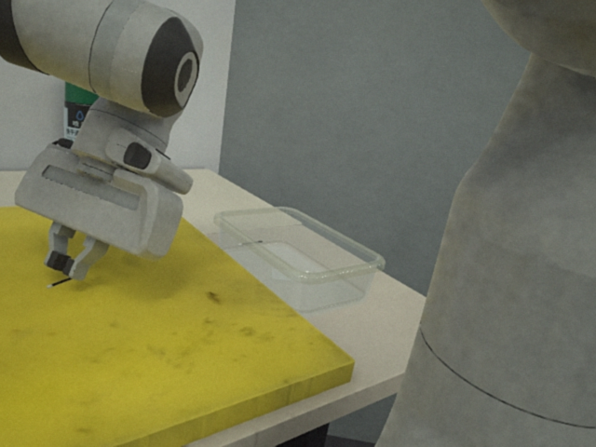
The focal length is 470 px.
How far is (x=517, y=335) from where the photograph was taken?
198 millimetres

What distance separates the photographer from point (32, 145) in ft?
3.05

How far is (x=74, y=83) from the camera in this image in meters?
0.42

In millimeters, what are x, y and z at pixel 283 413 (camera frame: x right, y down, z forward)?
(-12, 162, 401)

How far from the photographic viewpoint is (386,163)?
46.10 inches

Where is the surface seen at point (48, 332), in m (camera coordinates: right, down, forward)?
(-0.222, 0.098, 0.417)

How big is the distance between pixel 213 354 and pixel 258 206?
54.4cm

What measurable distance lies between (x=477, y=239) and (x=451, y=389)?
74 millimetres

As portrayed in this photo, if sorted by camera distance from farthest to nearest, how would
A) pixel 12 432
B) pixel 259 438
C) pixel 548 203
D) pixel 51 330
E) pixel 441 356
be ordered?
pixel 51 330 > pixel 259 438 > pixel 12 432 > pixel 441 356 > pixel 548 203

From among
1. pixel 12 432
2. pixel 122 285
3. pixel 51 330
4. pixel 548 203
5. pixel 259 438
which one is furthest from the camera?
pixel 122 285

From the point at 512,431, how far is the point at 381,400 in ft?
4.17

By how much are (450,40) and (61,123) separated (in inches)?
33.88

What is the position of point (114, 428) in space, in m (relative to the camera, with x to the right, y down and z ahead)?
(-0.129, 0.144, 0.328)

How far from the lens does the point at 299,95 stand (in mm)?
1135

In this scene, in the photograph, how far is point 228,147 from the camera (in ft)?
3.90

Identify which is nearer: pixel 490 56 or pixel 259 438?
pixel 259 438

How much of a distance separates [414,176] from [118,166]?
0.85m

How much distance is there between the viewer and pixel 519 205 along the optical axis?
19.9cm

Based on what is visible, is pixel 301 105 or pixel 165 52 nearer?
pixel 165 52

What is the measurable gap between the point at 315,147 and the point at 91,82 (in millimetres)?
795

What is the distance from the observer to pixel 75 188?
496mm

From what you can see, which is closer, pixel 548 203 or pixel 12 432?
pixel 548 203

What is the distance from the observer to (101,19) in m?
0.39
